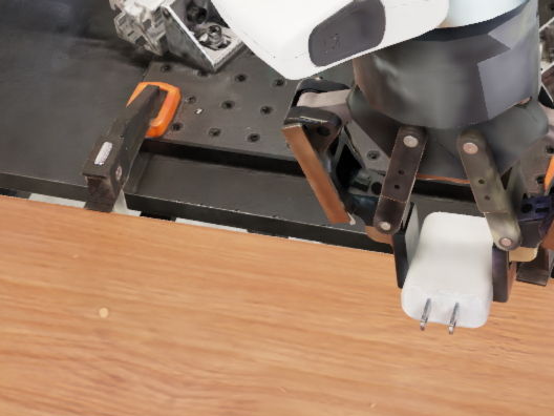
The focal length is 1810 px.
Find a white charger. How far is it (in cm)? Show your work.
Position in the image: (439, 262)
Edge pixels: (443, 324), (457, 214)
Span in the image = √((457 - 443)² + (324 - 214)²) = 111 px
Real span ≈ 5.2 cm
Depth = focal length × real span / span in the image = 1810 × 5.2 / 111 = 84.8 cm
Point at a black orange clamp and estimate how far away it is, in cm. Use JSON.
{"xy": [142, 113], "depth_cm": 111.0}
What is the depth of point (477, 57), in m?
0.68
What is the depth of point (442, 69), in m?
0.69
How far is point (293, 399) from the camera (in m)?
0.96
